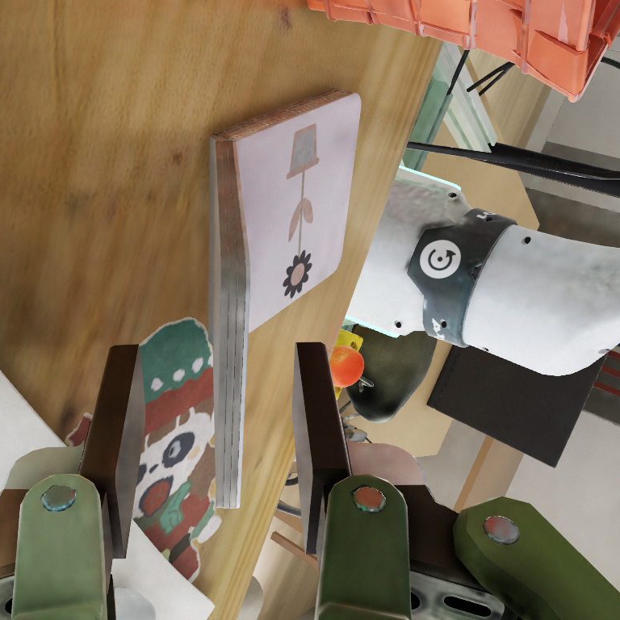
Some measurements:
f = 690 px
To be level with the small book at x=266, y=240, the gripper must still advance 8 cm.
Pixel x=179, y=601 is at a depth of 28 cm.
Along where the gripper points, the separation between its tips and pixel x=132, y=301 is 5 cm.
